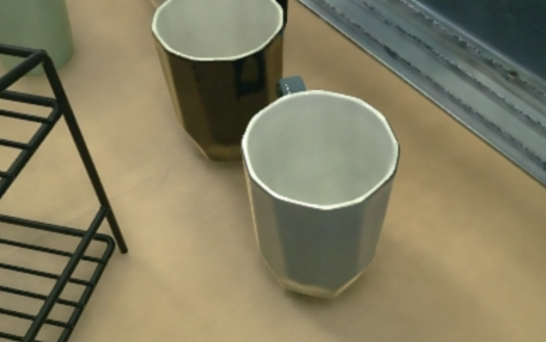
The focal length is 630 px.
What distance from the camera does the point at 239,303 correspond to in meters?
0.402

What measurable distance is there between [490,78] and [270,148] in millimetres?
253

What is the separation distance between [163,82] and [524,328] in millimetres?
337

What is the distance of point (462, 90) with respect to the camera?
51.8 centimetres

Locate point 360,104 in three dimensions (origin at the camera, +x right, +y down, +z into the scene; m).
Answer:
(0.050, -0.037, 0.352)

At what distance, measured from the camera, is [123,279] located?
41.8 centimetres

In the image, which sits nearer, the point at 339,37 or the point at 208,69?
the point at 208,69

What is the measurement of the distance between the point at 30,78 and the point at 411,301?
0.364 meters

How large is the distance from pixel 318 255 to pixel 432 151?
0.583 feet

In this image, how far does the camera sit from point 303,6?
601mm

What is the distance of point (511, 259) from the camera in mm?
411

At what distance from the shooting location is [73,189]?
468 mm

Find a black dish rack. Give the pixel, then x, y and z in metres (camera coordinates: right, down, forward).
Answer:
(14, 171), at (-0.113, 0.000, 0.292)

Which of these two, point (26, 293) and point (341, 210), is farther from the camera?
point (26, 293)

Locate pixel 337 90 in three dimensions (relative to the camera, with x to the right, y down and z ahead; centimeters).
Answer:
(5.4, -6.7, 52.3)

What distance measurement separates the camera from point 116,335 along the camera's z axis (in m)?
0.394

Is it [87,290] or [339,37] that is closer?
[87,290]

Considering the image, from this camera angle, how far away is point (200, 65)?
38.2 centimetres
